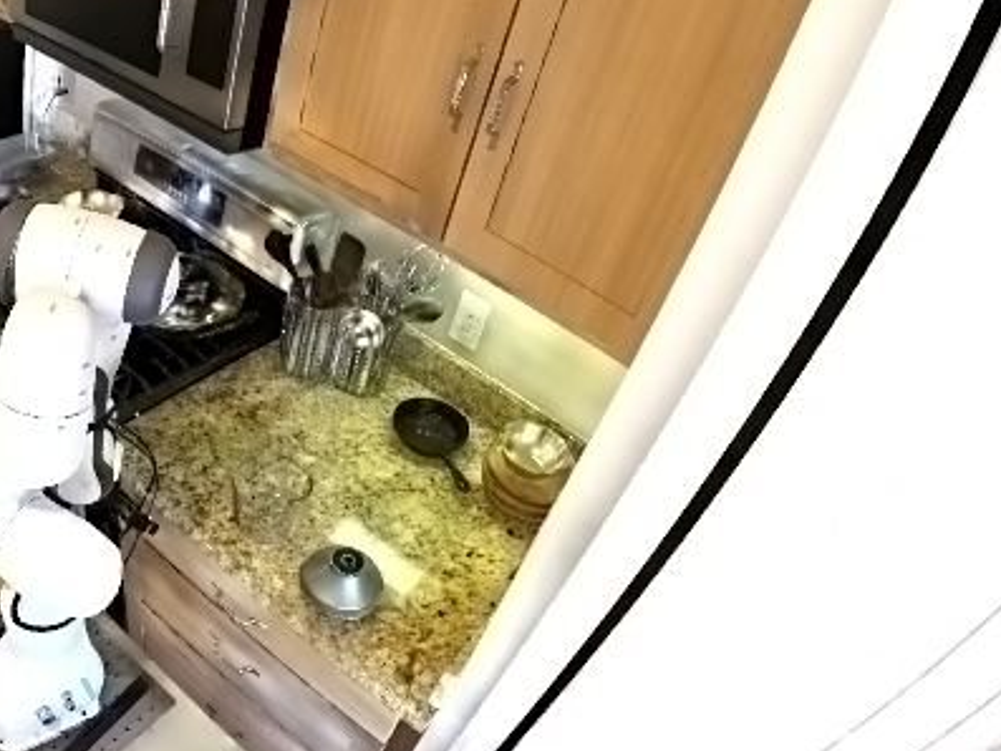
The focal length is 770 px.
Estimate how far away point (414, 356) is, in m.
1.635
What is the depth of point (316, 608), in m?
1.150
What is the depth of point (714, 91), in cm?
79.6
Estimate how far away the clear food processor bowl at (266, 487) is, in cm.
130.5
